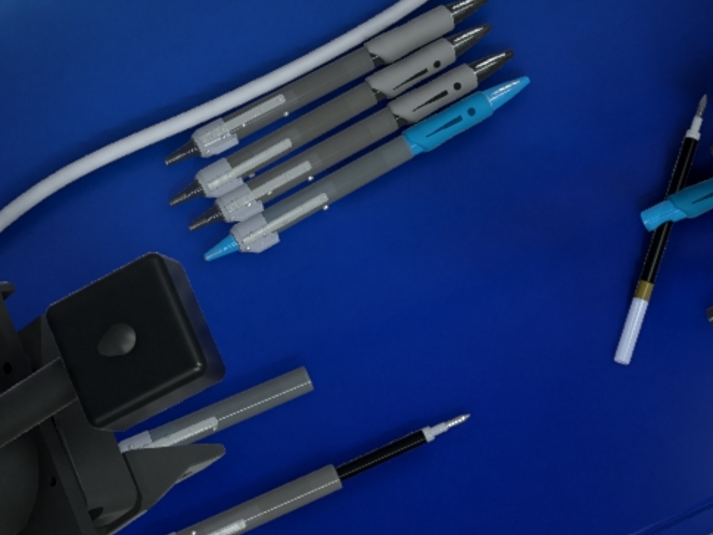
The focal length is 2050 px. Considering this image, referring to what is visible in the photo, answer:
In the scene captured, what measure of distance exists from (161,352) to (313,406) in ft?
0.583

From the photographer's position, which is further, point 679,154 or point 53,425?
point 679,154

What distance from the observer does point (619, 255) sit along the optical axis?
2.611 feet

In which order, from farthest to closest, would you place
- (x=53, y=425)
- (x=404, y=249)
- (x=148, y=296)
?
1. (x=404, y=249)
2. (x=53, y=425)
3. (x=148, y=296)

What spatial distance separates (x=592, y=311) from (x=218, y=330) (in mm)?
144

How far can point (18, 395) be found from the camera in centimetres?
62.9

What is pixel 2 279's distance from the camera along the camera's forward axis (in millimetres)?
791

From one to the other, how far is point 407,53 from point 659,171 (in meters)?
0.110

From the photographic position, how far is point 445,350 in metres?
0.785

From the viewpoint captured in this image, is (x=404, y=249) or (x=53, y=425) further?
(x=404, y=249)

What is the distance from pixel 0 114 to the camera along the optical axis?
808mm

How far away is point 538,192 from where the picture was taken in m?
0.802

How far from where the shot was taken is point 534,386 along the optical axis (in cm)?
78.2

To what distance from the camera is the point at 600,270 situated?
79.4cm

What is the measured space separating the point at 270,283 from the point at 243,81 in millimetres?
84

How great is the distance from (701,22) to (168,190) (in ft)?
0.734

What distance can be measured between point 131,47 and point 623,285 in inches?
8.52

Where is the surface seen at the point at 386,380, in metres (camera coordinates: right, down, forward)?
(0.012, 0.043, 0.782)

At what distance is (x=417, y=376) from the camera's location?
2.567 ft

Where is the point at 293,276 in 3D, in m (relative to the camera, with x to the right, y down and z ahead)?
(-0.024, 0.003, 0.792)

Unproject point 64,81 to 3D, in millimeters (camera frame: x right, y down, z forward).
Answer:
(-117, -74, 812)

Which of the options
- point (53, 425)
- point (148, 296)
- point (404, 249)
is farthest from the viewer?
point (404, 249)
